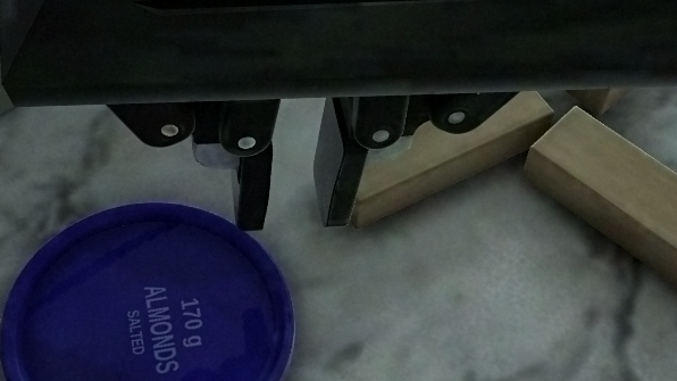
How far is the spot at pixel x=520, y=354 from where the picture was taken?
roughly 331 millimetres
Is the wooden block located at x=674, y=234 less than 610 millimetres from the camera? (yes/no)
yes
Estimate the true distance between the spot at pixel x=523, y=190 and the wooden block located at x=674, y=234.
roughly 51 millimetres
